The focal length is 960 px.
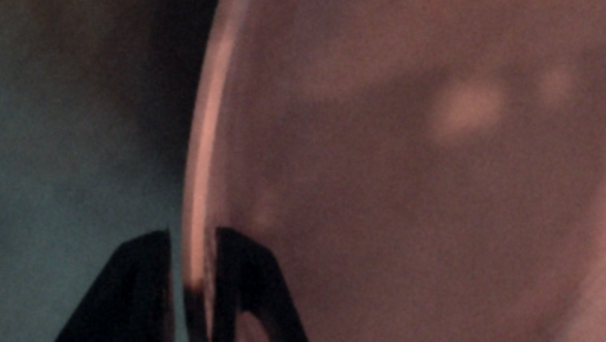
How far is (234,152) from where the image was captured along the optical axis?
0.151 metres

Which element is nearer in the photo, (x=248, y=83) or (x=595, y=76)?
(x=248, y=83)

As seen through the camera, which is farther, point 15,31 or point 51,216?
point 51,216

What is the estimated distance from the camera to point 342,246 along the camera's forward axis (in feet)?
0.592

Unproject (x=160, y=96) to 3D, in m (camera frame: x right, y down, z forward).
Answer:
(-0.029, -0.015, 0.193)

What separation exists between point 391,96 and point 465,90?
0.068 feet

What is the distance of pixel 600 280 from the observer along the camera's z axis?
0.250 m

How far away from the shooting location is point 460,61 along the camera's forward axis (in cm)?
18.2

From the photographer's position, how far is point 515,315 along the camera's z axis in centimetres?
23.3

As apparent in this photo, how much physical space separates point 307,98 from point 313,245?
30 millimetres

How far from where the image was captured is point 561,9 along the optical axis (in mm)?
197

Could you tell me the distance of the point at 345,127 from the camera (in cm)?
16.8

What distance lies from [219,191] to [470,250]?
0.080 metres

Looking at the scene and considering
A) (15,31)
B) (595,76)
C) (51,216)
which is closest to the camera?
(15,31)

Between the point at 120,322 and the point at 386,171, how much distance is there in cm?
6.9

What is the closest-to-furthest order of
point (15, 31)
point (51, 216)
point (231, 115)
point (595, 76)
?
point (231, 115), point (15, 31), point (51, 216), point (595, 76)

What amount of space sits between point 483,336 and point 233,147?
4.04 inches

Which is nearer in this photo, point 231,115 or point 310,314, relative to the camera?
point 231,115

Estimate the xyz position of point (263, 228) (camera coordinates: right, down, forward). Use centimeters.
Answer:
(-0.7, 1.0, 16.4)

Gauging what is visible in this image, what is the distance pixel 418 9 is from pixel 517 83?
0.126 ft

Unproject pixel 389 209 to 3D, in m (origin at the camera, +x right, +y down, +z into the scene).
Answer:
(0.017, 0.007, 0.185)

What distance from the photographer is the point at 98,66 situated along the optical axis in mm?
184

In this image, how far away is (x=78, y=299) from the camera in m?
0.207
